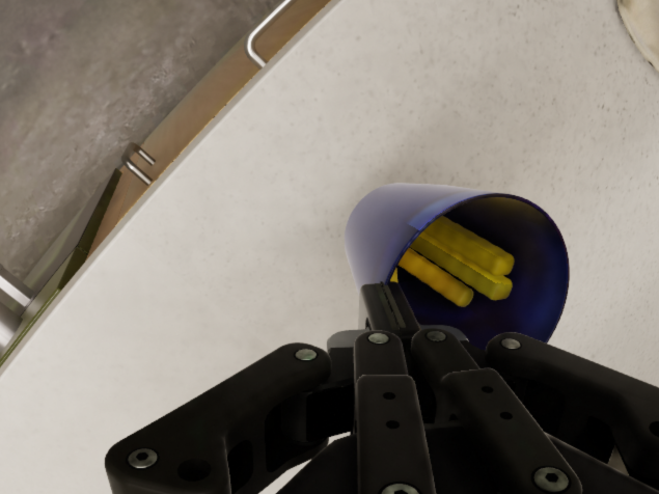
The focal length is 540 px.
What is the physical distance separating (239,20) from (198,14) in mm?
86

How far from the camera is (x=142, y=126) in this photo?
1.066 metres

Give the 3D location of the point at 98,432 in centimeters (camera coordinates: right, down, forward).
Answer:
(-14.4, 11.7, 30.1)

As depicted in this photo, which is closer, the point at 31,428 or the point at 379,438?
the point at 379,438

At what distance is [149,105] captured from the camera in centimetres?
105.6

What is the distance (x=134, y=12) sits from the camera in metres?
0.981

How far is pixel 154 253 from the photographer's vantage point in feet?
0.900

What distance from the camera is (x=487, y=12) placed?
0.281m

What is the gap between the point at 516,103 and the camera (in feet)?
1.000

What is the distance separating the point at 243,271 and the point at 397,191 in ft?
0.372

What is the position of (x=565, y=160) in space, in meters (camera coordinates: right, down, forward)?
(0.156, -0.057, 0.328)

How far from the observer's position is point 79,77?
3.253ft

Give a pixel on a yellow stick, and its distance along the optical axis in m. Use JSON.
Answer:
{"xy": [496, 287], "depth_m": 0.210}

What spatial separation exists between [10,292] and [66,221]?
61.6 cm

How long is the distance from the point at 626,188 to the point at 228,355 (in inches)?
11.86

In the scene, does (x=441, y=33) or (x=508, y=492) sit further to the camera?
(x=441, y=33)

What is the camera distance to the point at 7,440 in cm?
28.5
